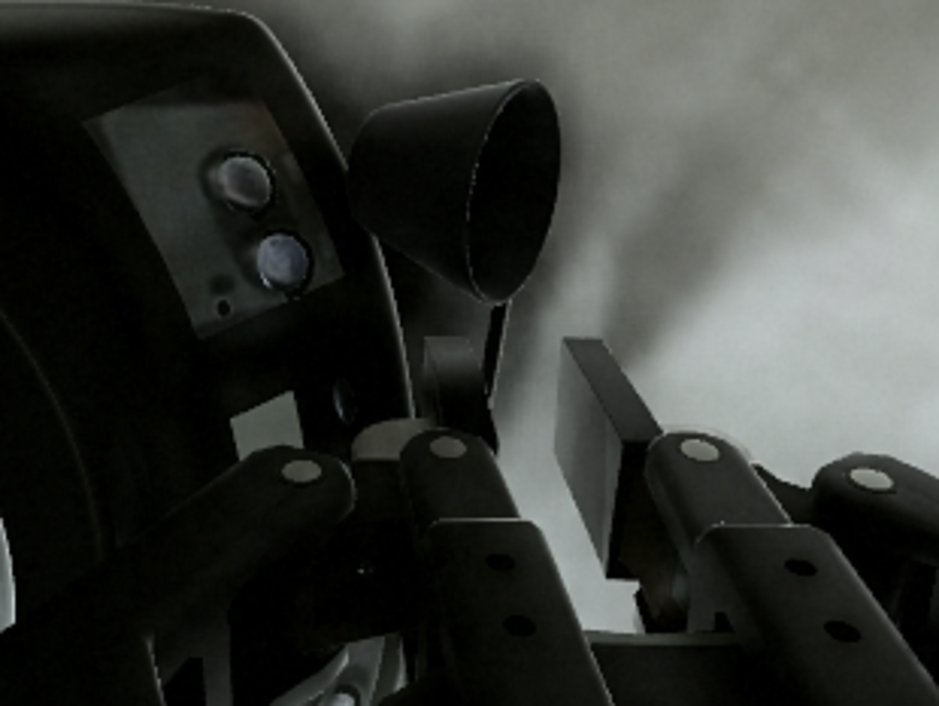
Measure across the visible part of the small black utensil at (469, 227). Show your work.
Physical span ≈ 3.6 cm
Edge pixels: (345, 187), (542, 251)
Span in pixels = sqrt((542 - 345)^2 + (251 - 187)^2) = 207 px
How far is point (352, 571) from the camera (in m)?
0.117
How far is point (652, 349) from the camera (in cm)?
17.5
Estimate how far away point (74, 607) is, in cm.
9.3
